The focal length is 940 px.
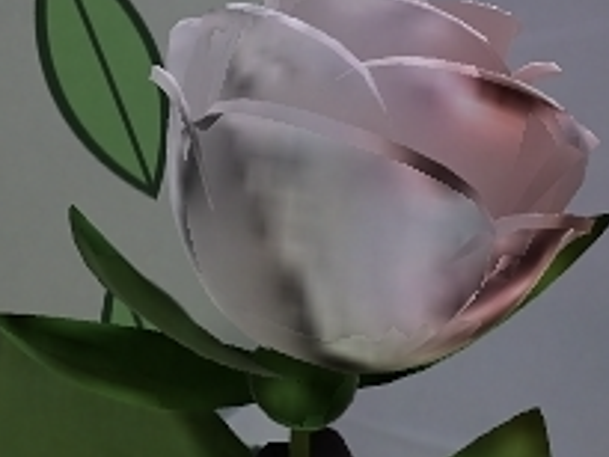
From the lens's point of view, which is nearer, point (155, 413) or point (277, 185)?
point (277, 185)

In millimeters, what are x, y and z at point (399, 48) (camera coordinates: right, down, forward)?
(9, -17, 89)

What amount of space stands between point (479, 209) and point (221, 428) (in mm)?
44

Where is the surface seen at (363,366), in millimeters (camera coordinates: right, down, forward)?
(6, 14, 96)

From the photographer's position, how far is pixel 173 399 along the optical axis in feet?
0.36

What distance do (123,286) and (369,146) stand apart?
2.5 cm

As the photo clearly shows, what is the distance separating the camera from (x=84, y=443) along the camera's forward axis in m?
0.12

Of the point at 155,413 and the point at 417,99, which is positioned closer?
the point at 417,99

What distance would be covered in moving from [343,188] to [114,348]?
0.04 meters

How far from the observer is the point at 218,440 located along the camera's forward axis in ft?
0.36

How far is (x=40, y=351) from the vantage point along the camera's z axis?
0.11m

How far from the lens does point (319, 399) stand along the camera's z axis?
9.8 cm

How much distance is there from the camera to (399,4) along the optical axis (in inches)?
3.49

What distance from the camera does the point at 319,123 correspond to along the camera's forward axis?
8.2 centimetres

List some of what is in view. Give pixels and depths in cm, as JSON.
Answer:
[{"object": "white rose", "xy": [349, 143], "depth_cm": 8.1}]

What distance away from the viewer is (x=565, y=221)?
0.287ft
